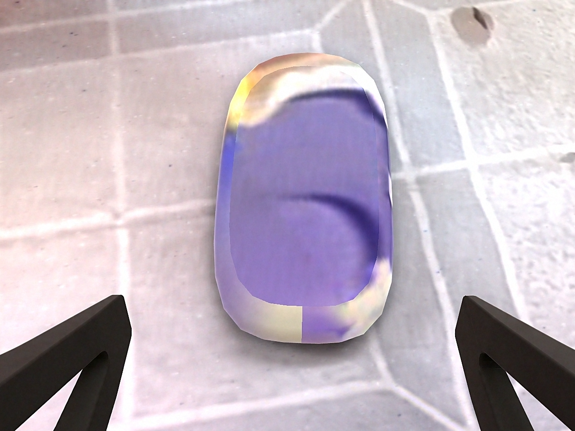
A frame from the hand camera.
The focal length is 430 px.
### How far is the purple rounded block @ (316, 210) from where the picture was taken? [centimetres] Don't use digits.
seventeen centimetres

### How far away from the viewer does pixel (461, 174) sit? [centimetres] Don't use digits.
twenty centimetres

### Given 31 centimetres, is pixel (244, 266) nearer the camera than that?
yes

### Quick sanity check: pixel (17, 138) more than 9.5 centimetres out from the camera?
yes

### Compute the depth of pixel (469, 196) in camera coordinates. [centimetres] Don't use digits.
twenty centimetres

